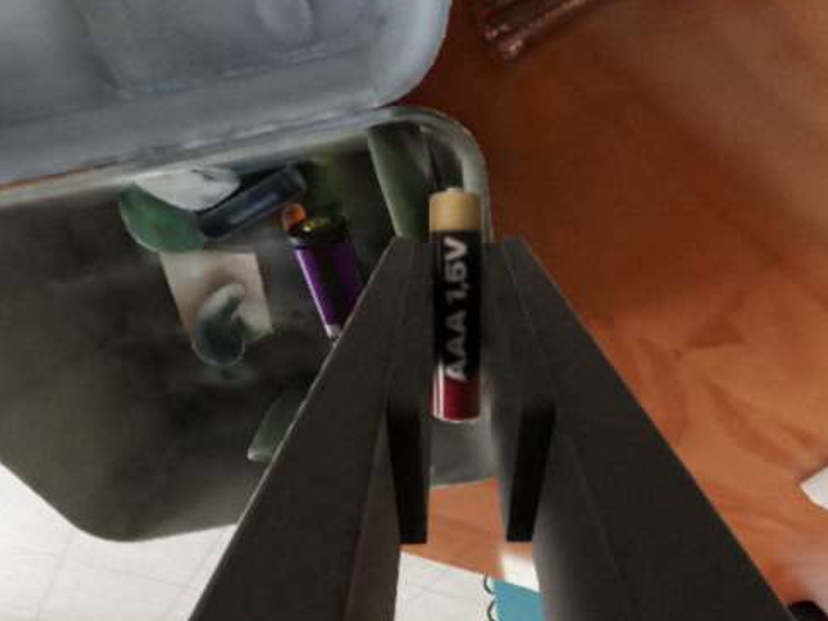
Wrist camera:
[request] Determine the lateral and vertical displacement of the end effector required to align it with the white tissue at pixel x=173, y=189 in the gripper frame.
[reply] Left: 9.4 cm / up: 0.5 cm.
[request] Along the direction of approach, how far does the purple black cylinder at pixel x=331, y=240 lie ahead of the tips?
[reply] 6.5 cm.
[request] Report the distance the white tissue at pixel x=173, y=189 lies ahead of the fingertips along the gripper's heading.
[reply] 6.9 cm.
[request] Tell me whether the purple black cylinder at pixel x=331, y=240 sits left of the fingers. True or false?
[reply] True.
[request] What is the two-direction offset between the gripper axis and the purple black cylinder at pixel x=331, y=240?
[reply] Left: 4.3 cm / down: 1.2 cm.
